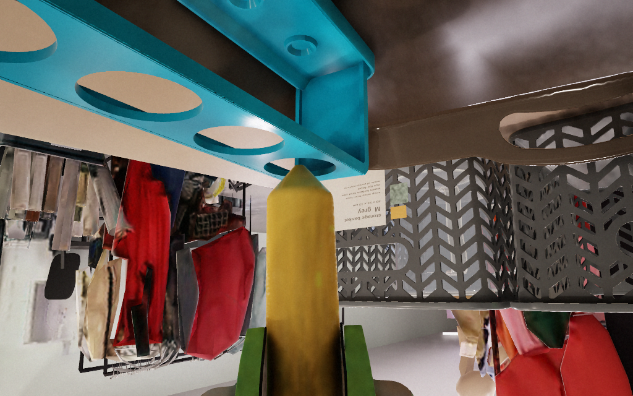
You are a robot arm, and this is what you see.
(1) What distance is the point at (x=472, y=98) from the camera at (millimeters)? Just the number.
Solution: 244
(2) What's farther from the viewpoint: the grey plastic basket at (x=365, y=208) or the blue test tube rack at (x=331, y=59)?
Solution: grey plastic basket
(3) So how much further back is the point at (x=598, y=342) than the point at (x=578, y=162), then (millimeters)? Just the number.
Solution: 993
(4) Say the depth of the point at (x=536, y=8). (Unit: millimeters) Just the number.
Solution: 164
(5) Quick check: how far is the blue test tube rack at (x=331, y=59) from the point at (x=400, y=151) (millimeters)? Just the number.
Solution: 112
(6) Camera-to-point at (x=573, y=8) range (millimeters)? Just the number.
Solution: 165
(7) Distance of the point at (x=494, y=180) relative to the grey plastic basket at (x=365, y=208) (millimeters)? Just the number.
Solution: 110
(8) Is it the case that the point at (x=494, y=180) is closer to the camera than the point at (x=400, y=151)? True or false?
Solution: False.
